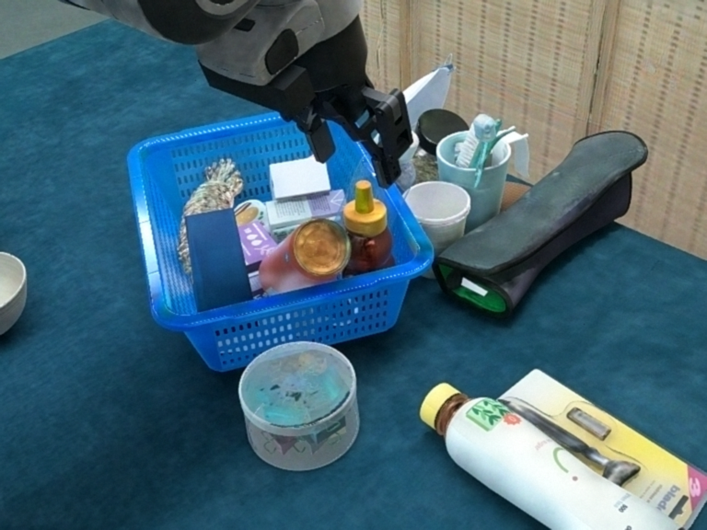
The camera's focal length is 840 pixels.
[request] distance camera the dark grey case located at x=502, y=247
(Unit: cm)
[reply] ~85.0 centimeters
[request] If I drew a straight line from the white bottle located at x=500, y=443 to the blue basket located at x=154, y=236, how long would it be? (Unit: cm)
[reply] ~39.7 centimeters
[request] Judging from the image, how far is the blue box located at x=215, y=287 from the clear round tub located at x=283, y=452? (Unit: cm)
[reply] ~17.3 centimeters
[request] How far from the point at x=704, y=237 is the dark grey case located at x=502, y=247? (Unit: cm)
[reply] ~81.8 centimeters
[request] how far away is the white bottle located at x=500, y=443 from the camera in this shot
(Unit: cm)
[reply] ~66.6 centimeters
[request] Which of the point at x=533, y=176 and the clear round tub located at x=283, y=452 is at the greater distance from the camera?
[reply] The point at x=533, y=176
